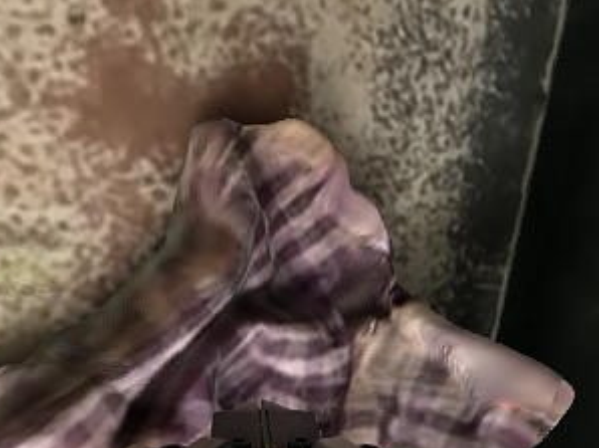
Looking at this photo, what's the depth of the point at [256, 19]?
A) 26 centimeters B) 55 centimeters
A
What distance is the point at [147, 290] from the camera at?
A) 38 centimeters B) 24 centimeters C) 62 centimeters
B
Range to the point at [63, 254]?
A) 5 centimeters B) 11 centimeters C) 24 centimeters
C
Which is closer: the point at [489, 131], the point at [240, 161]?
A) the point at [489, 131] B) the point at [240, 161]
B
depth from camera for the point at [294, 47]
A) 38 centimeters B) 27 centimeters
B
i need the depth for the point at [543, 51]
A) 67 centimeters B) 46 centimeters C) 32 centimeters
C
